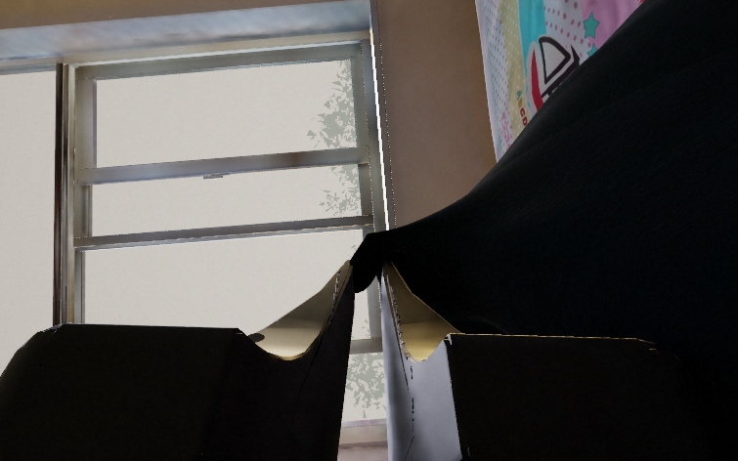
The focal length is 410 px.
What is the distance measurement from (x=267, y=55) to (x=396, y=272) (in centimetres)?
168.8

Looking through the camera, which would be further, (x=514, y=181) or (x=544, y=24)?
(x=544, y=24)

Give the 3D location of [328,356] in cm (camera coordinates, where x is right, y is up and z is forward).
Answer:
(-0.9, -2.8, 9.1)

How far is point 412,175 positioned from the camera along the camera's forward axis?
136.2 cm

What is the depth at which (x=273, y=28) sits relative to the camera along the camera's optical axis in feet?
5.136

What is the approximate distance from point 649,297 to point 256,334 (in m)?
0.064

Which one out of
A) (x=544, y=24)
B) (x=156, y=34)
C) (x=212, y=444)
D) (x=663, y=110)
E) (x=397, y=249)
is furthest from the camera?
(x=156, y=34)

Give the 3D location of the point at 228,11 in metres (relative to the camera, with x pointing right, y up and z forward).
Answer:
(-0.496, 0.773, 1.447)

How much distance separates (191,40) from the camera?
62.90 inches

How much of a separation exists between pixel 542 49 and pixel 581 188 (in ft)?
2.370

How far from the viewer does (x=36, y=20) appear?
145.0cm

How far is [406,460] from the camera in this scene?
68 mm

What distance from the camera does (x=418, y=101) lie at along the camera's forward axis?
1.392 metres

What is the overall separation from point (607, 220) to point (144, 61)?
6.329ft

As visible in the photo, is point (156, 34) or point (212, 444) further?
point (156, 34)

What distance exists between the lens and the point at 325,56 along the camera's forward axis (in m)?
1.606

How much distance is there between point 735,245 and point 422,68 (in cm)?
148.6

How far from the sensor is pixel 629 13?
18.74 inches

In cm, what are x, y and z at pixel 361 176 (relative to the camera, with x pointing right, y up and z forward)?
(-3.0, 20.8, 157.6)

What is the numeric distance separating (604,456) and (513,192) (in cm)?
7.7

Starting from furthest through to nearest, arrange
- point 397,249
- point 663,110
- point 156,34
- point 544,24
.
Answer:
point 156,34
point 544,24
point 397,249
point 663,110

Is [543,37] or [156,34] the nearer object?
[543,37]

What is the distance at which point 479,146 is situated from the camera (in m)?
1.370
